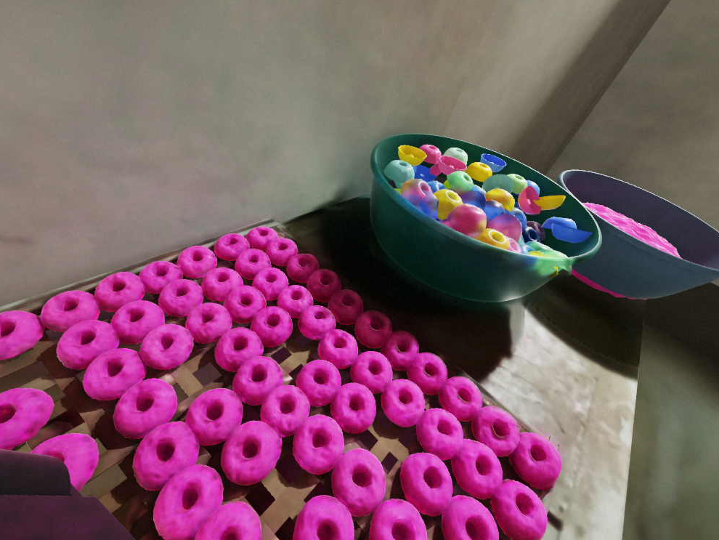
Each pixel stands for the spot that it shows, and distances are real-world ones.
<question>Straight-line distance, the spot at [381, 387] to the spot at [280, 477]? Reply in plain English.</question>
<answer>The straight-line distance between the spot at [381, 387] and the spot at [280, 477] is 5.9 in.</answer>
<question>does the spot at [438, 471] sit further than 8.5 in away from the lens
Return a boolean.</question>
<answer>True</answer>
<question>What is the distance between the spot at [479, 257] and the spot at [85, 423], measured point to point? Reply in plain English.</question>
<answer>In the real scene, the spot at [479, 257] and the spot at [85, 423] are separated by 21.1 in, point to point.</answer>
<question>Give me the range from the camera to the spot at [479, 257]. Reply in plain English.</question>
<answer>From where the picture was taken, the spot at [479, 257] is about 18.1 in away.</answer>
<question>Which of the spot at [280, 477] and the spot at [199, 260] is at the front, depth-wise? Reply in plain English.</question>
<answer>For the spot at [280, 477] versus the spot at [199, 260], closer to the camera is the spot at [280, 477].</answer>
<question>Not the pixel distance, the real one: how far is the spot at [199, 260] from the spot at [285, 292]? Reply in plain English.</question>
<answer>A straight line from the spot at [199, 260] to the spot at [285, 292] would be 6.2 in long.</answer>
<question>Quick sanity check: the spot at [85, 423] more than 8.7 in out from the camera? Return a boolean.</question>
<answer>True</answer>
